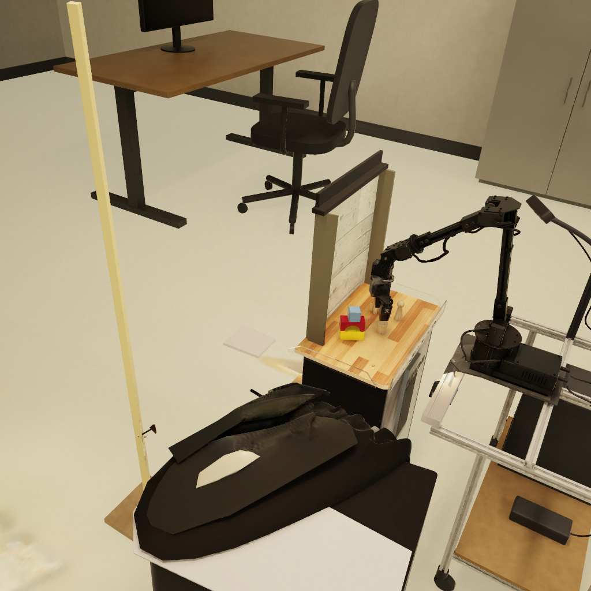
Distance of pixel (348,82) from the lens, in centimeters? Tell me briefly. The depth of pixel (348,82) is 282.5 centimetres.
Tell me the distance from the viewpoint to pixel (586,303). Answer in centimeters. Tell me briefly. The distance between the lens and pixel (586,303) is 143.8 centimetres.
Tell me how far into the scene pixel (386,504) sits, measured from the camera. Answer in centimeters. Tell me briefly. The camera sees pixel (386,504) at a depth of 112.4 centimetres.
